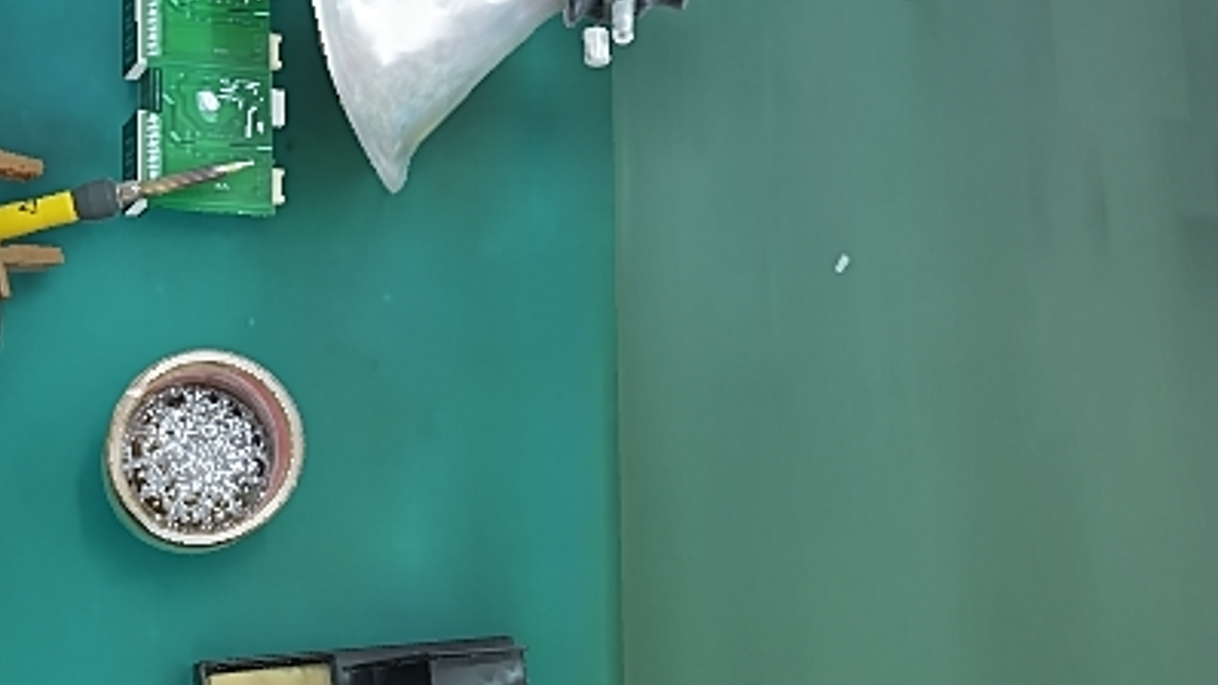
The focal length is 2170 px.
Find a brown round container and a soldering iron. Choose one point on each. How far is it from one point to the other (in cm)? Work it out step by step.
Brown round container: pixel (212, 365), depth ≈ 100.2 cm
Soldering iron: pixel (105, 203), depth ≈ 102.6 cm
Difference across the image ≈ 9.1 cm
Depth difference = 102.6 − 100.2 = 2.4 cm
Total distance = √(difference across the image² + depth difference²) = √(9.1² + 2.4²) = 9.4 cm
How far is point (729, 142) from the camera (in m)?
1.155
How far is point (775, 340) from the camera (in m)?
1.131
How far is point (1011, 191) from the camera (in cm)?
118.1
